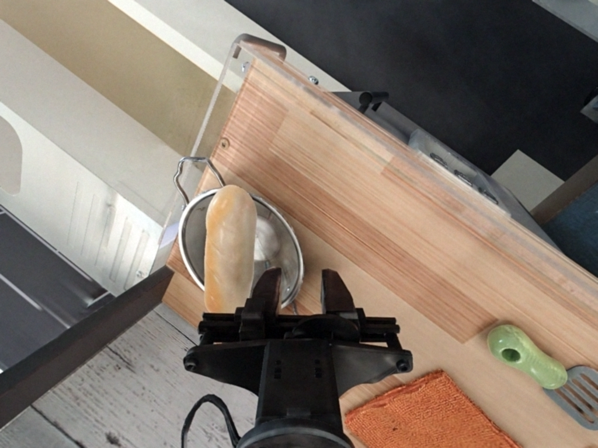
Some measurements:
What's the range from the camera to the point at 232,441 in inches? -> Around 4.3 inches
In this image, which is closer: the point at 169,6 or the orange cloth at 448,419? -> The orange cloth at 448,419
Quick one: depth of the bun at 231,252 in inches? -> Around 7.2 inches
The point at 215,72 and the point at 593,107: which of them is farther from the lens? -> The point at 593,107
